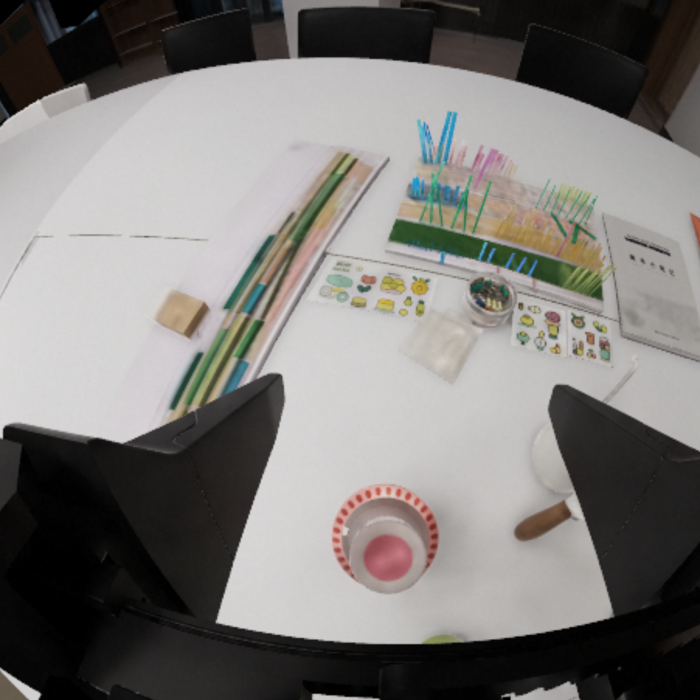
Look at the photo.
(1) How far apart, point to point, are the translucent packet seen at (447, 336) and the spot at pixel (632, 570)? Give it in centimetres. Digits only.
Solution: 35
(2) farther from camera: the grey book seen at (651, 292) than the spot at pixel (374, 587)?
Solution: Yes
(3) how far away is the cartoon sticker sheet seen at (401, 292) from the camera in this shot
Give it in centimetres. Digits only.
Solution: 43
(4) I need to know: is the long striped rectangular sheet seen at (269, 247) nearer the camera than the translucent packet seen at (447, 336) is?
Solution: No
(5) What's the z-distance of the spot at pixel (404, 624) from the camera? Give it in centimetres. Digits only.
Solution: 28
(6) Which has the larger depth value, the colourful board seen at (478, 230) or the spot at pixel (221, 187)?
Solution: spot at pixel (221, 187)
